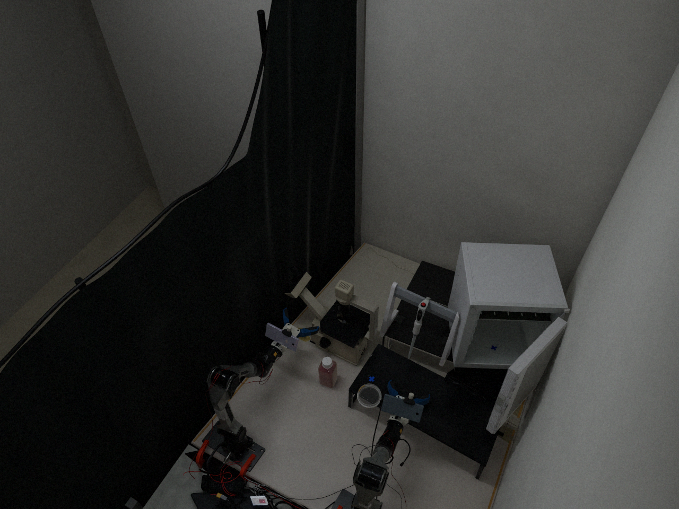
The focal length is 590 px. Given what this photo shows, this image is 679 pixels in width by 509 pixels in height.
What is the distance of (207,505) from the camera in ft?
7.213

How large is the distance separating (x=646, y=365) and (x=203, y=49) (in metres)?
2.240

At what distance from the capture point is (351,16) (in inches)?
78.67

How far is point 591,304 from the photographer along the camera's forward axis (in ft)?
5.134

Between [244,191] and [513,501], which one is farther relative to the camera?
[244,191]

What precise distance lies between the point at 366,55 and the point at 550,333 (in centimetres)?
116.5

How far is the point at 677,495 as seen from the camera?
0.528 m

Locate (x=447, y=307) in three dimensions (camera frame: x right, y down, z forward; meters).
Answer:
(0.466, 0.227, 2.528)

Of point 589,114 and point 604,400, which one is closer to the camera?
point 604,400

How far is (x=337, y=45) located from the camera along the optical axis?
2023 mm

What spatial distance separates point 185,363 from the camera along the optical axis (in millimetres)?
2261

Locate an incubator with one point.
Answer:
[489, 288]

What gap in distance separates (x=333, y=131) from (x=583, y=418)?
1.511 m

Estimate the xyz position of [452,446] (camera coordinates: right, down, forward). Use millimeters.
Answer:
(408, 695, 2127)

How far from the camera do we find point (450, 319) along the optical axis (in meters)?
2.211

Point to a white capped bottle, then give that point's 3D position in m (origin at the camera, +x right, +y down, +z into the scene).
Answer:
[330, 376], at (-0.037, 0.487, 2.352)

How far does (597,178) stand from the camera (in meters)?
2.040

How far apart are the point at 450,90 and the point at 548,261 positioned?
71.2 cm

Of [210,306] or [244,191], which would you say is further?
[210,306]
